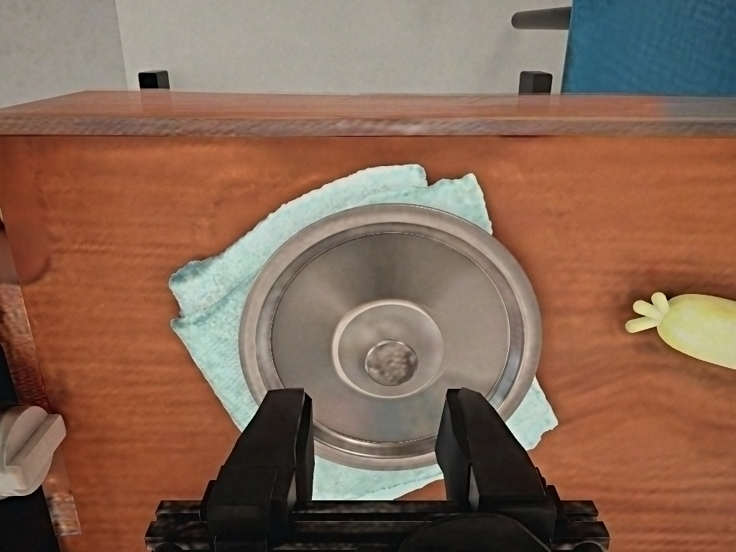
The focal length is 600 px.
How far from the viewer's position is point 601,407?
21.8 cm

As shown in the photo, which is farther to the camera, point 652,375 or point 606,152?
point 652,375

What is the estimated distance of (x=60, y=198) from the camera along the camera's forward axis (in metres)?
0.189

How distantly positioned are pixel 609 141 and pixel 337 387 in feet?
0.385

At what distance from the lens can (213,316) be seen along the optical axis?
196mm

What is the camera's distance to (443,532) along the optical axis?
0.117m

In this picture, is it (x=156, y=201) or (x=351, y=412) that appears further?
(x=351, y=412)

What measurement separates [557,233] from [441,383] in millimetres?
63

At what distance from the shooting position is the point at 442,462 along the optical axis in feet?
0.563

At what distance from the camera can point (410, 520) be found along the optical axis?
134 mm

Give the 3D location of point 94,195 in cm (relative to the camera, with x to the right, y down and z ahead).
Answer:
(-8.6, -2.5, 18.9)

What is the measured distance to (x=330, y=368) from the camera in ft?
0.657

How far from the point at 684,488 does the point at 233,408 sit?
0.176 meters

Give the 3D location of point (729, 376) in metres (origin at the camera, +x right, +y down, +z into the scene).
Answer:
(0.129, 0.036, 0.213)

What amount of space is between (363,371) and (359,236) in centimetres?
4.7

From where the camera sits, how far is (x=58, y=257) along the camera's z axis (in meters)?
0.197

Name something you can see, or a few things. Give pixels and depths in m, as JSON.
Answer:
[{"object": "yellow green handled utensil", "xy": [713, 320], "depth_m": 0.184}]
